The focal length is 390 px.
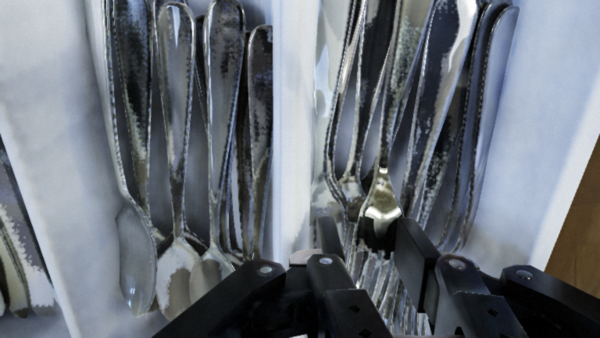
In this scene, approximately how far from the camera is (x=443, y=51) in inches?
5.81

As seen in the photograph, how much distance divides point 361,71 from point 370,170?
0.150ft

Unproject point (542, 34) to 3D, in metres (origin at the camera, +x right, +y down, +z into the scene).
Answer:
(0.084, -0.047, 0.134)

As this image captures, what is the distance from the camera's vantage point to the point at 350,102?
16.9 centimetres

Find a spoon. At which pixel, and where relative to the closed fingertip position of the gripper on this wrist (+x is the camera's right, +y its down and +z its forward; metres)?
(134,287), offset (-0.110, 0.030, 0.025)

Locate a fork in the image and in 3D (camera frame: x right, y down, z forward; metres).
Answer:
(383, 230), at (0.036, 0.026, 0.165)

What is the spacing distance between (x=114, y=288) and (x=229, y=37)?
0.132 metres

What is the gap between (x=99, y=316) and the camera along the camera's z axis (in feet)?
0.590

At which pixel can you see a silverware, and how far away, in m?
(29, 274), 0.216 m

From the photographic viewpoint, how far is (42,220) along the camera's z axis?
141 mm

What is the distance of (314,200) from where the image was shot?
0.181 m

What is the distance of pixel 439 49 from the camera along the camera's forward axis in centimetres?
14.7

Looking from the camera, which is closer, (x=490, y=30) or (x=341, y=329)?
(x=341, y=329)

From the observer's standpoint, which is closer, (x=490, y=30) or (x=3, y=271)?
(x=490, y=30)

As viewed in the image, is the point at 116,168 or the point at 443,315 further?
the point at 116,168

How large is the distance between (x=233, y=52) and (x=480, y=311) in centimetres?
12.0

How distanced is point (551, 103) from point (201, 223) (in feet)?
0.528

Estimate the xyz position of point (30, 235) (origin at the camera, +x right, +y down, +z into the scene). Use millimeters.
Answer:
(-140, 35, 201)

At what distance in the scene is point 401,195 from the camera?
0.174m

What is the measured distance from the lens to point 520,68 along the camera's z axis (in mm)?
146
